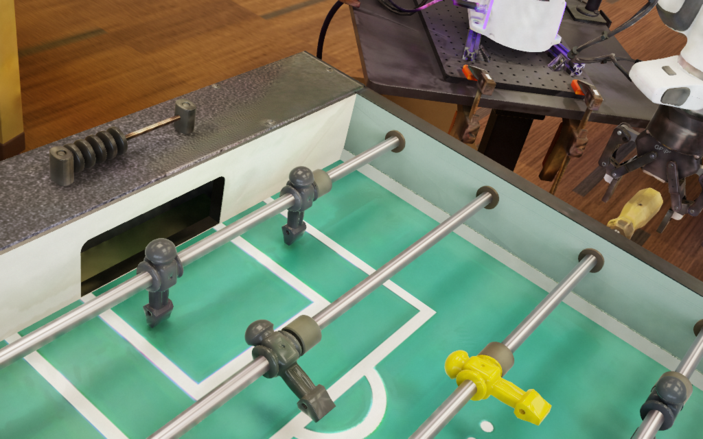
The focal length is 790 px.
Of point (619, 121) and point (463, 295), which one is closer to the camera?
point (463, 295)

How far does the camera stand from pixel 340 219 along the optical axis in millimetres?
1028

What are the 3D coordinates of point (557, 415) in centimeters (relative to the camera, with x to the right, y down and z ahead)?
(22.0, 20.9, 84.3)

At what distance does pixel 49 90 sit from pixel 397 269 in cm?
192.8

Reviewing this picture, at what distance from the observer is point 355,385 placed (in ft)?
2.68

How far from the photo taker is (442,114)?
2299 mm

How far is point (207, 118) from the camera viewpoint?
942mm

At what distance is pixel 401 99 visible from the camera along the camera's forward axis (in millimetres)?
2317

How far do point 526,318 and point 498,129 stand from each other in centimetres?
76.1

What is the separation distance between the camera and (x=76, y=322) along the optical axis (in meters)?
0.70

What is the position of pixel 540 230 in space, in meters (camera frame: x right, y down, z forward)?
(0.233, 0.014, 0.974)

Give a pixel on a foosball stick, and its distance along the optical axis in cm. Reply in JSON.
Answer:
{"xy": [469, 374], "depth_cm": 74.2}

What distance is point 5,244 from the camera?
714 millimetres

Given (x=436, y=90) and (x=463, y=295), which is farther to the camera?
(x=436, y=90)

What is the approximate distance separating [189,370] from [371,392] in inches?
7.33

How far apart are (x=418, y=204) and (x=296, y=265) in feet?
0.72

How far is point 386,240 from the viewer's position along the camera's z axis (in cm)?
101.4

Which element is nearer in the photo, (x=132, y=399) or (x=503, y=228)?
(x=132, y=399)
